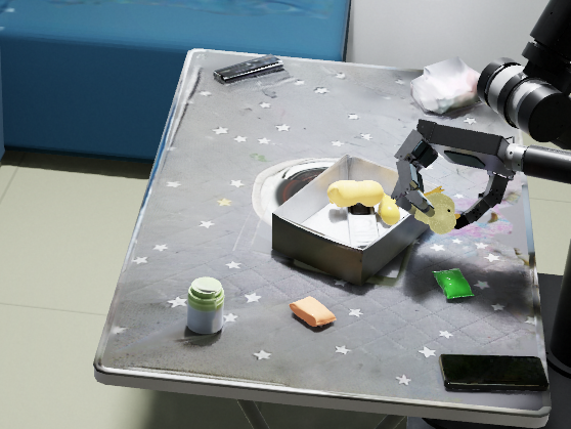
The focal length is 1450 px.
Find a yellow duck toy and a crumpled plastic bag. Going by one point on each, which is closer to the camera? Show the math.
Yellow duck toy: pixel (366, 198), depth ≈ 254.2 cm
Crumpled plastic bag: pixel (434, 90), depth ≈ 293.1 cm
Compare the depths: 254.2 < 293.1
Closer to the camera: yellow duck toy
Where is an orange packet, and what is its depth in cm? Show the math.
Location: (306, 310)
Opposite edges: (297, 301), (327, 323)
Apparent size = √((327 − 297)² + (323 − 301)²) = 37 px
Actual size ≈ 6.1 cm
Distance = focal length × actual size ÷ apparent size = 1450 × 6.1 ÷ 37 = 239.1 cm
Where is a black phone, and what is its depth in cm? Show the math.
Location: (452, 365)
Opposite edges: (440, 371), (545, 374)
Apparent size = √((545 − 440)² + (374 − 371)²) = 105 px
Actual size ≈ 16.0 cm
Distance = focal length × actual size ÷ apparent size = 1450 × 16.0 ÷ 105 = 221.0 cm
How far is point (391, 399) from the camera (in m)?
2.136
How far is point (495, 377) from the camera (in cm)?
217.9
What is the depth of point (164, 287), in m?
2.359
